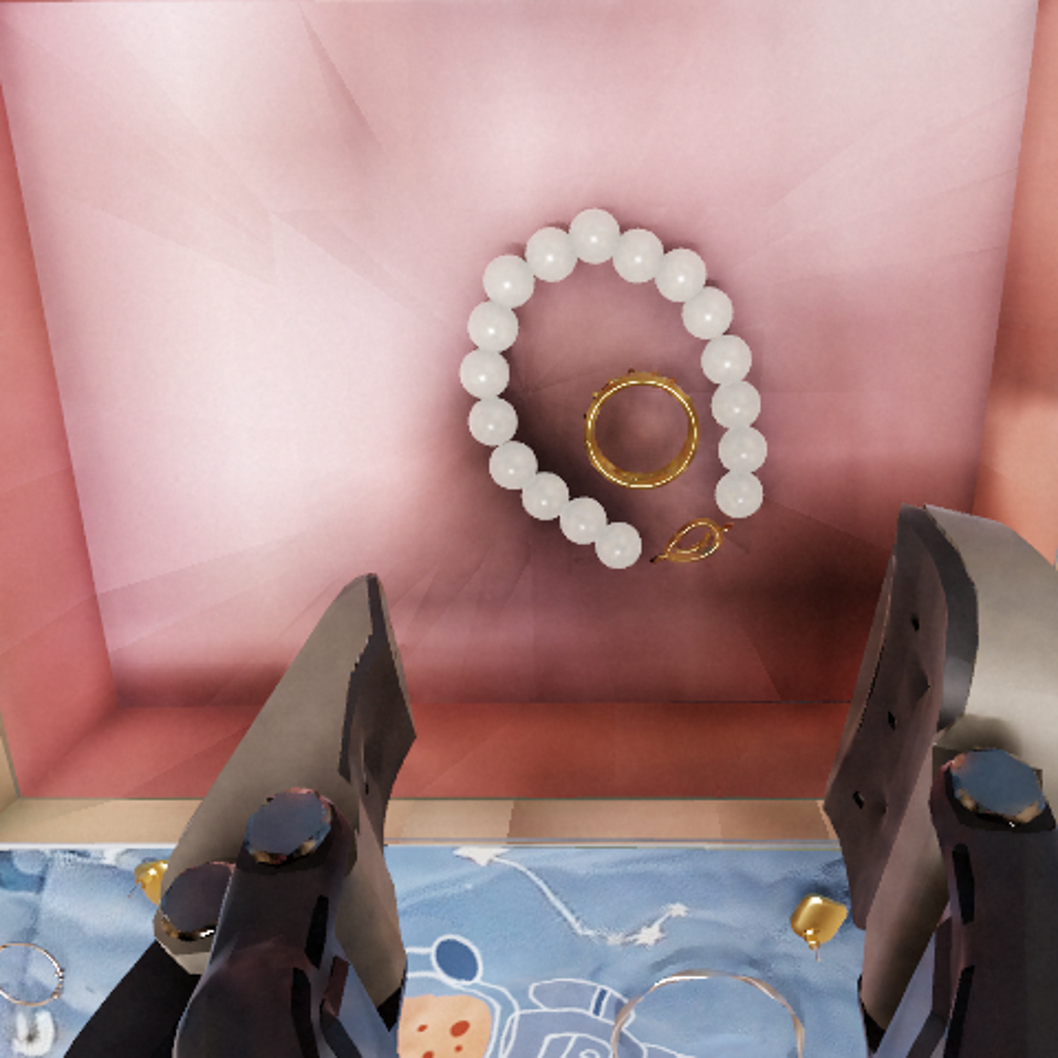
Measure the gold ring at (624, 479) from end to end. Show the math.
Real size ≈ 2.3 cm
Opposite edges: (584, 428), (700, 428)
Apparent size = 700 - 584 = 116 px
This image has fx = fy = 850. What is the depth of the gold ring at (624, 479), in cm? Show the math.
Distance from the camera = focal length * real size / apparent size = 850 * 2.3 / 116 = 16.9 cm
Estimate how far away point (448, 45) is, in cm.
15.9
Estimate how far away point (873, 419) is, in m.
0.18
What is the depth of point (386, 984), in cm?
9.7
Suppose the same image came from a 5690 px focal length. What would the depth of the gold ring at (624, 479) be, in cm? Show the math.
Distance from the camera = focal length * real size / apparent size = 5690 * 2.3 / 116 = 112.8 cm
